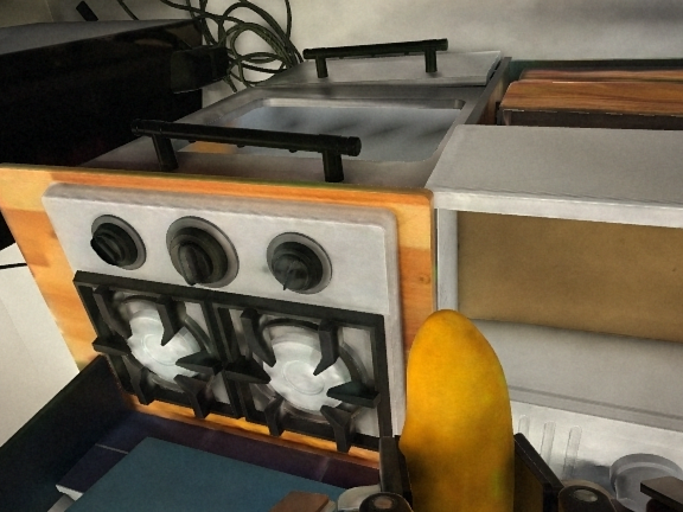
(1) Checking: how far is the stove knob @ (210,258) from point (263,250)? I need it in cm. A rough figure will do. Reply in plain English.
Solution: Around 4 cm.
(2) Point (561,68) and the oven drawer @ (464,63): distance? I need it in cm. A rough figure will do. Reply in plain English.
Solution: Looks like 15 cm.
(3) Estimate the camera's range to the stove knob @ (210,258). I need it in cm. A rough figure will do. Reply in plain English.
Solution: 37 cm.
